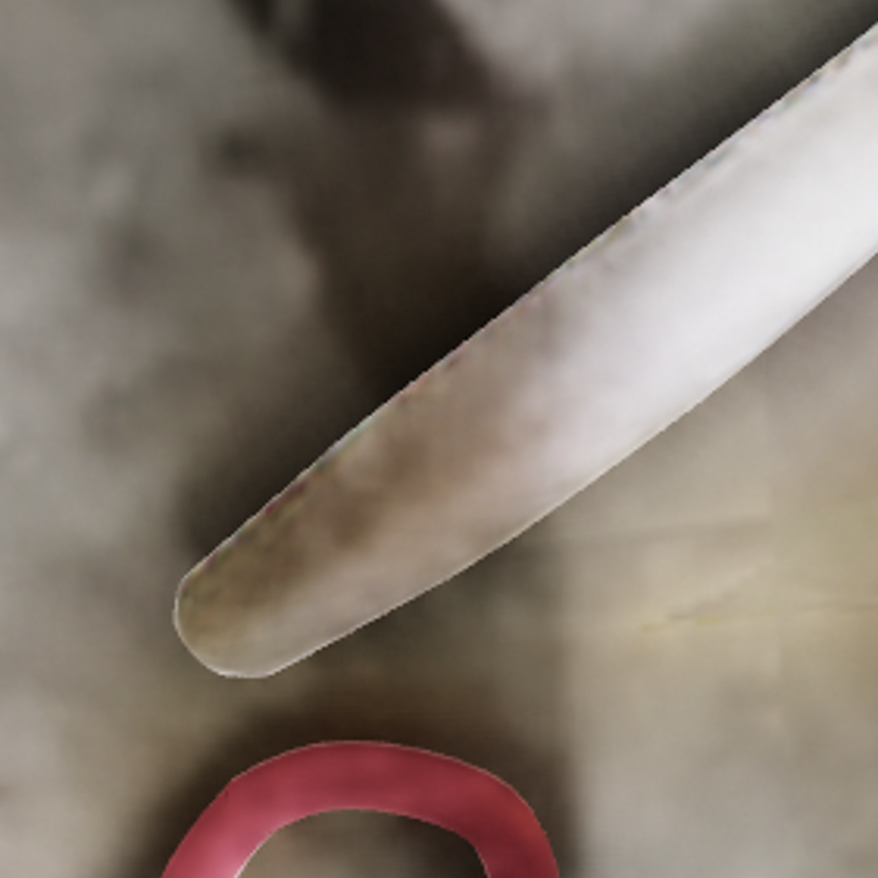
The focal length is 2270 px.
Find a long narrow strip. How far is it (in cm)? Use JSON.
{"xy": [760, 185], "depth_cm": 13.0}
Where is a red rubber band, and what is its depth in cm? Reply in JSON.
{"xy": [485, 817], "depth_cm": 16.1}
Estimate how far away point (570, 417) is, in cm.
13.7
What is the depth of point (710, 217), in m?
0.131
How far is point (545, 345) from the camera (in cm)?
13.6
